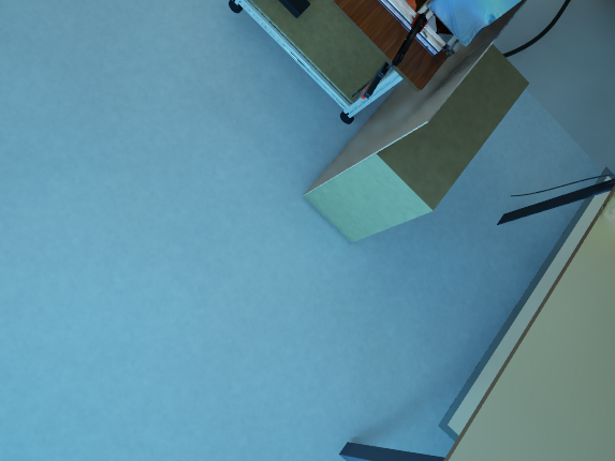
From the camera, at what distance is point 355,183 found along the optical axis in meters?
2.536

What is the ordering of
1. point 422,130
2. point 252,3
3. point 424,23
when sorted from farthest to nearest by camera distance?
1. point 252,3
2. point 422,130
3. point 424,23

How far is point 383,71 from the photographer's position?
223.5 cm

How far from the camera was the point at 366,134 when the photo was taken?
2744 millimetres

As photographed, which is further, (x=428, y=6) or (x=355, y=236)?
(x=355, y=236)

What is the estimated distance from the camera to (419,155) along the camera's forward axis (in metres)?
2.381

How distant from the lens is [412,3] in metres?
2.259

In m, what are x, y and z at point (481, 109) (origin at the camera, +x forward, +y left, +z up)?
(2.508, -0.571, 0.397)

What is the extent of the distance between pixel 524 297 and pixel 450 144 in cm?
100.5

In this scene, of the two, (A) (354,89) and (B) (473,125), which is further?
(A) (354,89)

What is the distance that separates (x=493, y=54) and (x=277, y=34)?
780 millimetres

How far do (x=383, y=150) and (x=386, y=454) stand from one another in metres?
0.966

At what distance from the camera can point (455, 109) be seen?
246.8cm

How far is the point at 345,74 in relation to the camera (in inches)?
112.85

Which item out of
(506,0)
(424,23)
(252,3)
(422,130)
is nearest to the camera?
(506,0)

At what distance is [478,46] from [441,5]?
0.580 feet

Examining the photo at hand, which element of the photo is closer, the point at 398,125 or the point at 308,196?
the point at 398,125

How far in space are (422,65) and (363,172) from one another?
0.388m

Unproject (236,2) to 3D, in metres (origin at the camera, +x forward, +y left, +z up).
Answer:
(2.807, 0.260, 0.837)

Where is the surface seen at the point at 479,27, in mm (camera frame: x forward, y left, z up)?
(2188, -492, 583)

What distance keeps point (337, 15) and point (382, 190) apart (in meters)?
0.827

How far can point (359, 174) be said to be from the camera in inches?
97.48

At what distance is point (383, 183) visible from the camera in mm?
2425
